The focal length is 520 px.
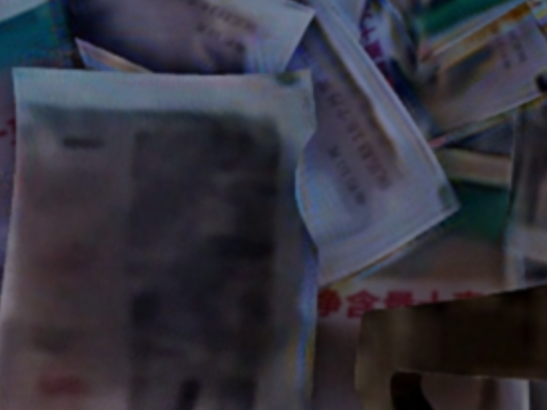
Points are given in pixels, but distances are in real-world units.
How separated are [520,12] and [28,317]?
0.163 meters

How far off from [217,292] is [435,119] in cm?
7.7

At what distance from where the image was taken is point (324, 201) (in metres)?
0.141

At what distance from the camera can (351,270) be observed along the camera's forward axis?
0.449 feet

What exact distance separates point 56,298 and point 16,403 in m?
0.028

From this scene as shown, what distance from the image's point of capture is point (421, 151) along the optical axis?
132mm

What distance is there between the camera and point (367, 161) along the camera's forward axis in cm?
13.8

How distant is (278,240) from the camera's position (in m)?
0.139

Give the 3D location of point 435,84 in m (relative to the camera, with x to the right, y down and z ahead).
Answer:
(0.048, -0.033, 0.143)

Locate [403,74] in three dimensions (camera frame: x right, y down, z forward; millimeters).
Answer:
(38, -36, 144)

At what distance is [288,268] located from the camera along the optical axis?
139 mm

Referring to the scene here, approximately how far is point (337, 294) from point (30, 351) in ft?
0.262

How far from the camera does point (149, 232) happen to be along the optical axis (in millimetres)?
127

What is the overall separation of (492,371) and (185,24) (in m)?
0.127

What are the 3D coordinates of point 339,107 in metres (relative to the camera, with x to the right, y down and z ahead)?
(0.019, -0.026, 0.142)

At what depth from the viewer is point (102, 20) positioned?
0.146m

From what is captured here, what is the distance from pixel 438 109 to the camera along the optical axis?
145mm
